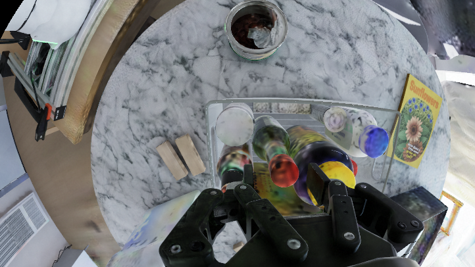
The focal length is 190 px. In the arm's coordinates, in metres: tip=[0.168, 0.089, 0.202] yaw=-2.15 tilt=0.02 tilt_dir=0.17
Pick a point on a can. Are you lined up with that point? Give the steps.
Can: pixel (248, 28)
Spot straight below the gripper: (263, 129)
Offset right in the image: about -0.026 m
Offset up in the image: about 0.172 m
Image right, in the arm's axes = (cos(yaw), sin(yaw)) = (cos(-2.15), sin(-2.15)) = (-0.547, -0.837)
Image up, in the arm's axes = (-sin(yaw), cos(yaw)) = (0.837, -0.547)
Move = offset right * image right + offset up * image up = -0.026 * (-0.547, -0.837) + 0.172 * (0.837, -0.547) = (0.158, -0.072) m
New position = tip + move = (0.168, 0.089) + (0.158, -0.072) = (0.326, 0.017) m
Distance to move = sqrt(0.158^2 + (-0.072)^2) = 0.174 m
Lined up (within 0.02 m)? 0.174 >= 0.02, so no
